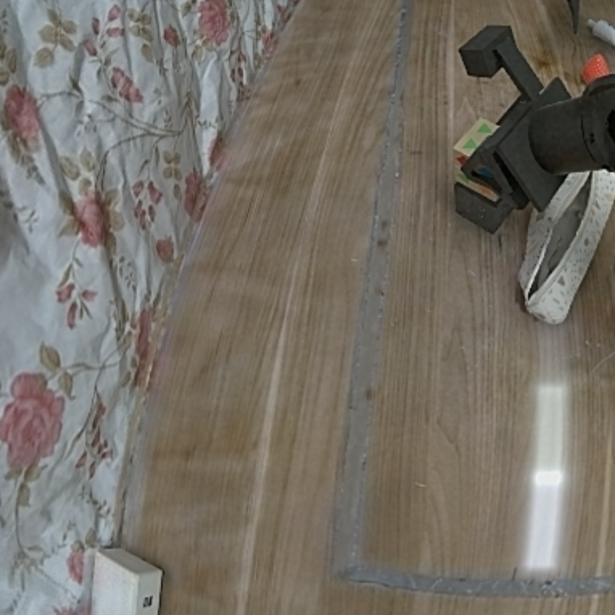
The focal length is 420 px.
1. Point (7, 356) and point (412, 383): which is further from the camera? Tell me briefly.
Point (412, 383) is more distant.
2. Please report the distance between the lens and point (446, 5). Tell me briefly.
Approximately 61.2 centimetres.
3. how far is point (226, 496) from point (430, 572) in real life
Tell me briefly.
~22.0 centimetres
